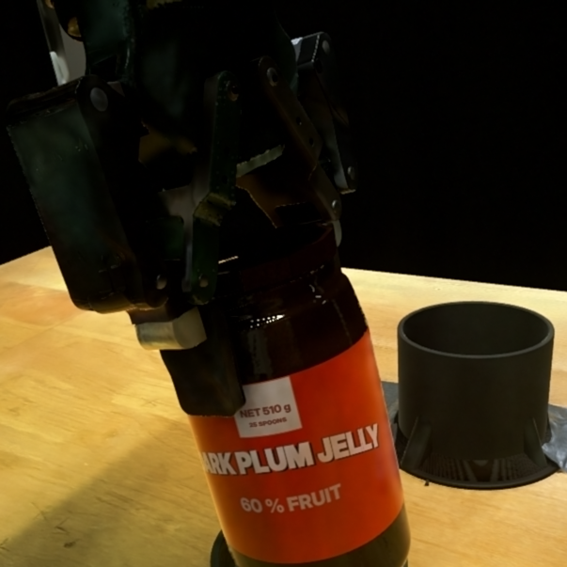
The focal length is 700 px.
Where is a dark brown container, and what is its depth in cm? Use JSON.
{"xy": [303, 376], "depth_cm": 22.0}
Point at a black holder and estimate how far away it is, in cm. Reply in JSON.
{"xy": [474, 435], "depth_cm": 35.9}
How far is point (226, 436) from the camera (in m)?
0.233
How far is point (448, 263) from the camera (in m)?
0.892
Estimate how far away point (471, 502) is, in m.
0.350
